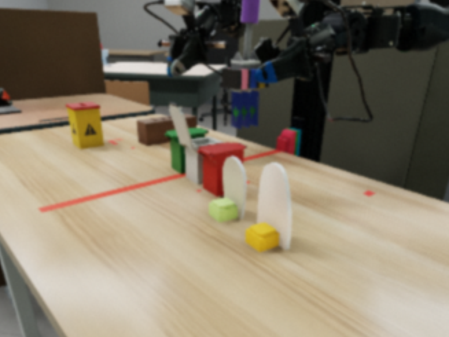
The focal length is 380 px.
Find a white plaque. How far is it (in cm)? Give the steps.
Pixel: (258, 237)
Opposite edges: (268, 164), (268, 248)
Span in the image = 248 - 164 = 84 px
Actual span ≈ 10.8 cm
Depth = focal length · actual span / span in the image = 380 · 10.8 / 84 = 48.9 cm
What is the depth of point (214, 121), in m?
2.462
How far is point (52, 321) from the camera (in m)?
0.380
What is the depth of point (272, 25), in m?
1.563
